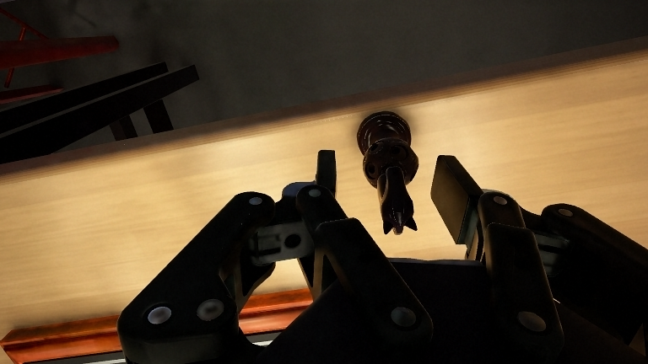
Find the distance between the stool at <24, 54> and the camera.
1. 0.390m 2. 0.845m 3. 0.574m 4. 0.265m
2.
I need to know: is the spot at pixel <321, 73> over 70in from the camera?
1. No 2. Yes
1.
